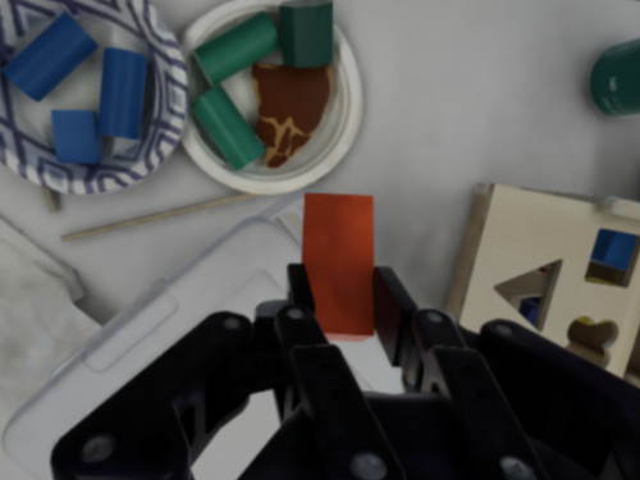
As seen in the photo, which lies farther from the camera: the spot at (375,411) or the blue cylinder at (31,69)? the blue cylinder at (31,69)
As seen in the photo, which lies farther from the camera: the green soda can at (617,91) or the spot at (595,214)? the green soda can at (617,91)
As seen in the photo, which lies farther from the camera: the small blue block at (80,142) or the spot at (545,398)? the small blue block at (80,142)
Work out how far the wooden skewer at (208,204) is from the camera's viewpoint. roughly 345 mm
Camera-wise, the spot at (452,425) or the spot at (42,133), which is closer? the spot at (452,425)
